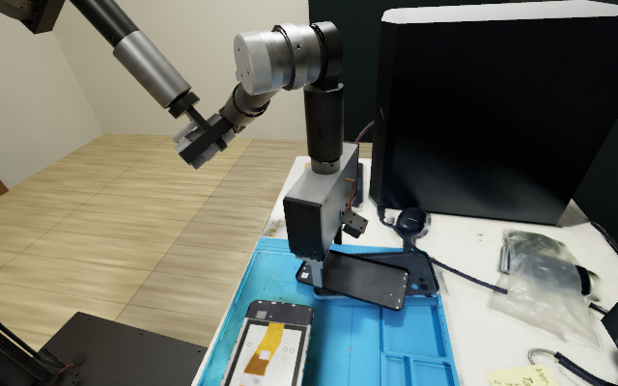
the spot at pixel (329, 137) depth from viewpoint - 32.2 centimetres.
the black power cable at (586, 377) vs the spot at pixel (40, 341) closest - The black power cable at (586, 377).
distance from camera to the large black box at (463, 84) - 44.4 centimetres.
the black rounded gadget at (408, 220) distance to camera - 54.9 centimetres.
